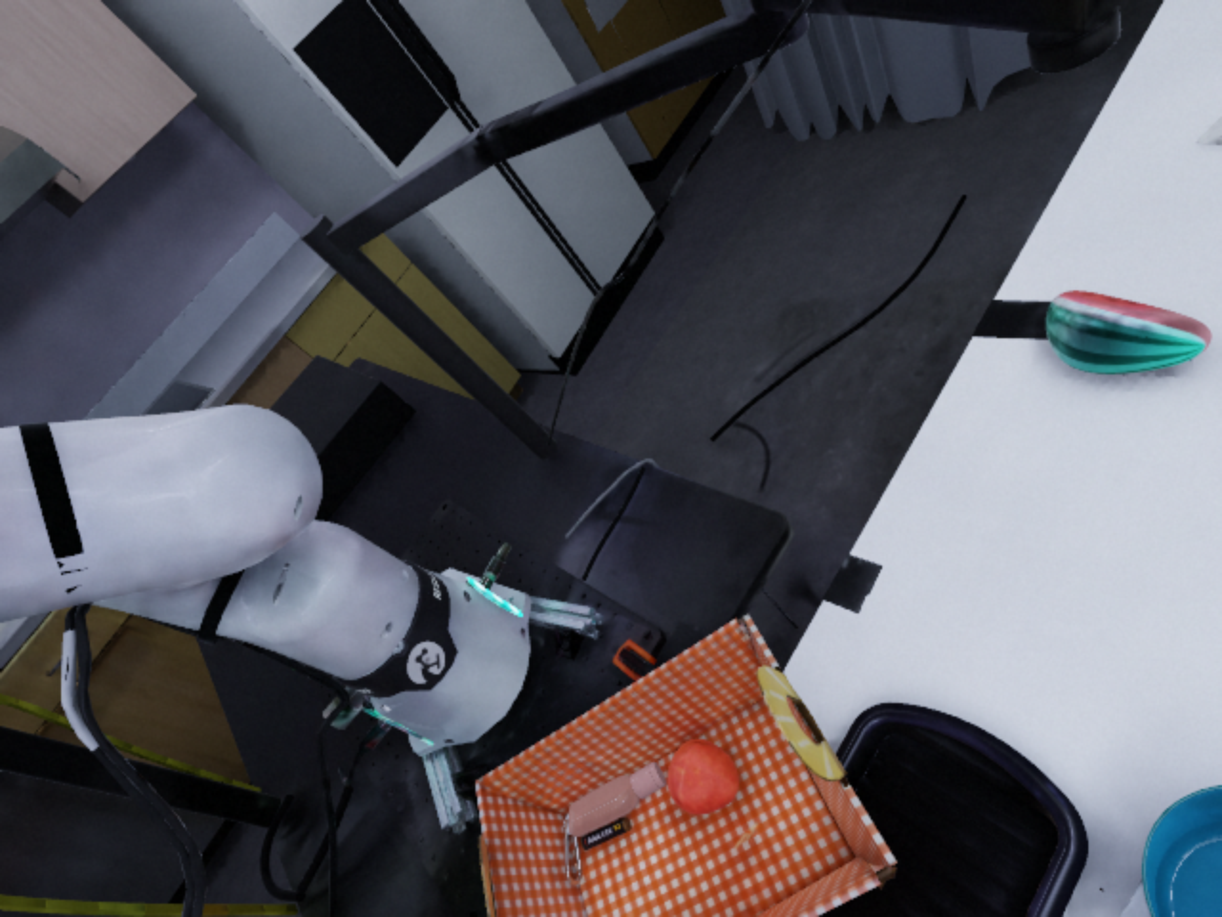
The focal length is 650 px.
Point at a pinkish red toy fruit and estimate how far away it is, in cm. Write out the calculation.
Location: (716, 780)
Edge pixels: (668, 776), (738, 776)
Span in the image = 738 - 668 = 70 px
Real span ≈ 5.4 cm
Distance = focal length · real span / span in the image = 650 · 5.4 / 70 = 50.1 cm
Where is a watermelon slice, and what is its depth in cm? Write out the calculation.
Location: (1119, 327)
Edge pixels: (1119, 374), (1134, 301)
Span in the image = √((1134 - 1119)² + (374 - 301)²) = 75 px
Real span ≈ 6.1 cm
Distance = focal length · real span / span in the image = 650 · 6.1 / 75 = 52.9 cm
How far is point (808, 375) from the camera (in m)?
1.825
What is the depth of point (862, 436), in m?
1.611
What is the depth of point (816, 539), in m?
1.517
